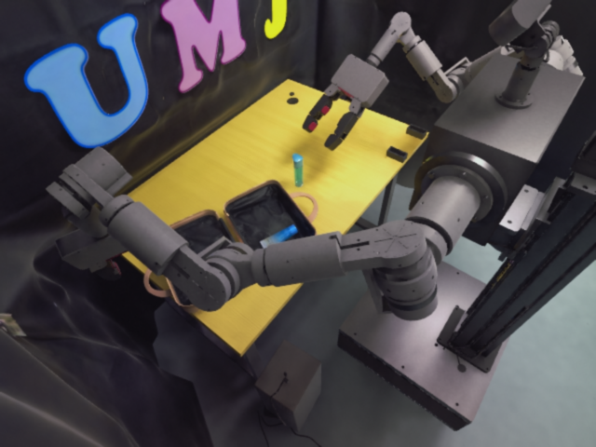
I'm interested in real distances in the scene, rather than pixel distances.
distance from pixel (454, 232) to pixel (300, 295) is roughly 5 feet
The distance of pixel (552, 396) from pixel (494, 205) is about 5 feet.
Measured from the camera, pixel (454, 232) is 2 feet away.
